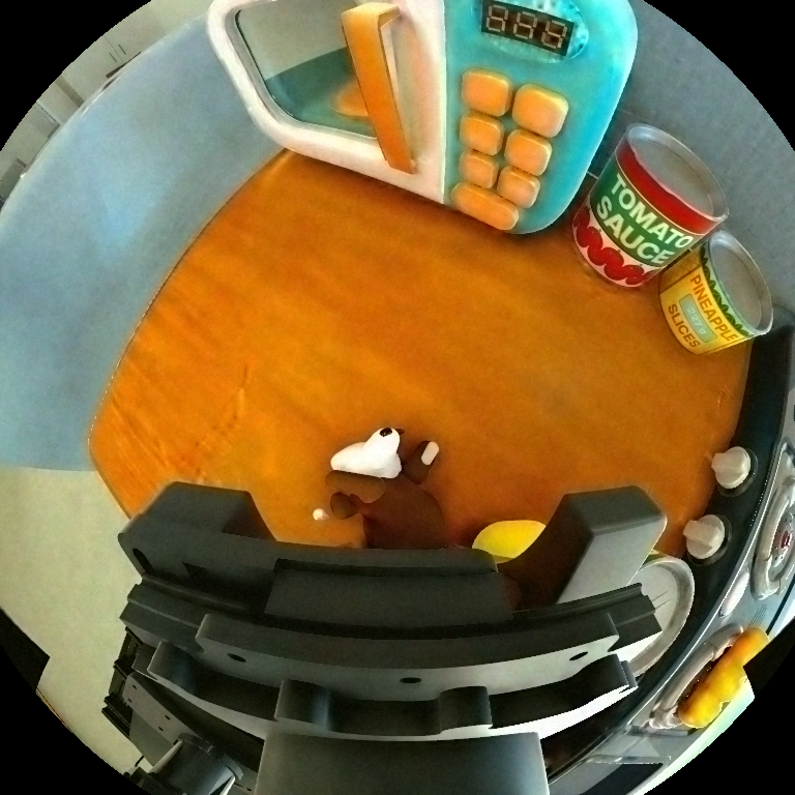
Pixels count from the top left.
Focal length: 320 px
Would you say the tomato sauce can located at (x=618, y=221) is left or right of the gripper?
right
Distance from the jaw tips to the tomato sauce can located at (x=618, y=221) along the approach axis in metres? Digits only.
0.041
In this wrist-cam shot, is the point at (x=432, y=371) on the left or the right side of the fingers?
right
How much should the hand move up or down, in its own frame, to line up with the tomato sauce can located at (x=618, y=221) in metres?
up 0.165
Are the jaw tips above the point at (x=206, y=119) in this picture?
no
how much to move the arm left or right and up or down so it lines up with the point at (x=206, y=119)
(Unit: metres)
left 0.184 and up 0.299
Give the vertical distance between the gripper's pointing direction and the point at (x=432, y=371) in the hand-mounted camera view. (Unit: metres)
up 0.077
